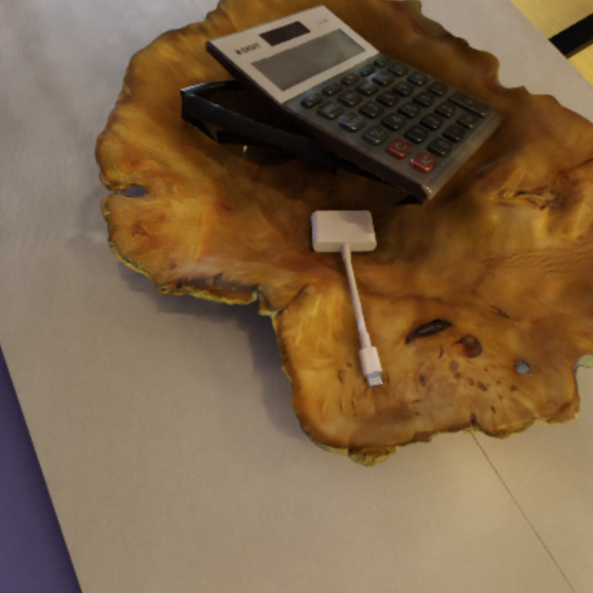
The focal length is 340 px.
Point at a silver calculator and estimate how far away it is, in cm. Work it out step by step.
Location: (375, 119)
Edge pixels: (243, 30), (465, 161)
Size in pixels = √((465 - 243)² + (161 - 30)²) = 258 px
Actual size ≈ 14.0 cm
Depth = focal length × actual size / size in pixels = 340 × 14.0 / 258 = 18.4 cm
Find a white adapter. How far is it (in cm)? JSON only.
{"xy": [355, 228], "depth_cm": 20.5}
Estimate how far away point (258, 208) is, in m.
0.213
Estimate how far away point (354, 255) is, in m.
0.211
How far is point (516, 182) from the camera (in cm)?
19.7
